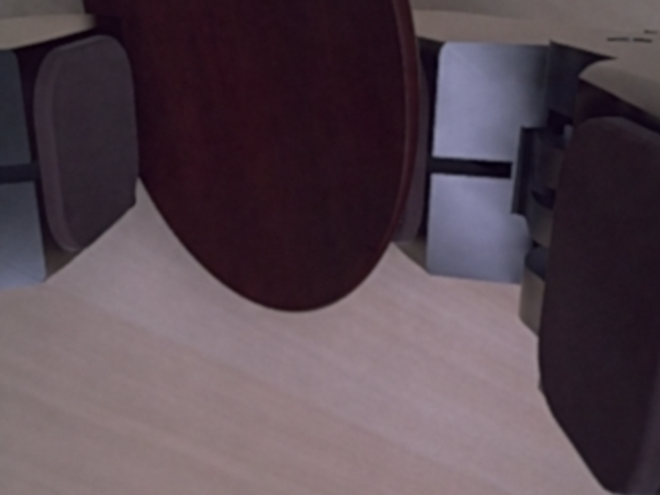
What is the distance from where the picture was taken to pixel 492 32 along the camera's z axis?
113mm

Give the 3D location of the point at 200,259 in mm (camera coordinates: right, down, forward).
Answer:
(-24, 2, 146)

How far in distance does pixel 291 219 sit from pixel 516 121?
42mm

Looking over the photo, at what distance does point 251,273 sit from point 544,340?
6.9 centimetres

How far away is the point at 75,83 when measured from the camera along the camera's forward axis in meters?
0.110

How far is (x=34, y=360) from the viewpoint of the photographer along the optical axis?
0.173 metres

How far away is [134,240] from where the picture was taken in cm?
16.5

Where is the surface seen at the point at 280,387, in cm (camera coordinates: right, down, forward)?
(-1.2, 3.3, 18.1)

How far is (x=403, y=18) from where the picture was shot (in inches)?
3.77

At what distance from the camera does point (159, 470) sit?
186 millimetres

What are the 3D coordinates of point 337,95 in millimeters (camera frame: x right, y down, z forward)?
(1, -22, 115)

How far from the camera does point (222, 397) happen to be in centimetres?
18.1

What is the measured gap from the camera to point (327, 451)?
18.9 centimetres

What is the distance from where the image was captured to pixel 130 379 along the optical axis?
177 mm
